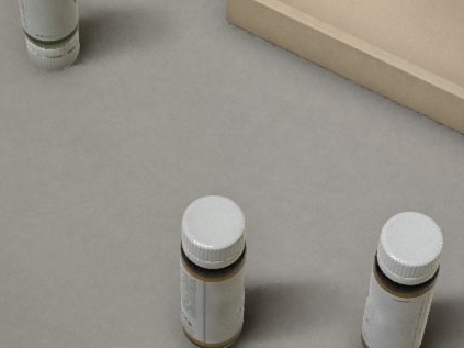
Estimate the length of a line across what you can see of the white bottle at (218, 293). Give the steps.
Actual span ≈ 2.4 cm
Opposite edges: (181, 293), (244, 293)
Span in the image = 244 − 181 = 63 px
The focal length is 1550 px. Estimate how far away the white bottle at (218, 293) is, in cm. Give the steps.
Distance = focal length × actual span ÷ span in the image = 1550 × 2.4 ÷ 63 = 59.0 cm
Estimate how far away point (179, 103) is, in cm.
67.3
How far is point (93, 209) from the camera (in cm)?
64.0
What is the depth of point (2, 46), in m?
0.685
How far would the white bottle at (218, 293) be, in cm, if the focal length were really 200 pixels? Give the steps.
Distance = focal length × actual span ÷ span in the image = 200 × 2.4 ÷ 63 = 7.6 cm
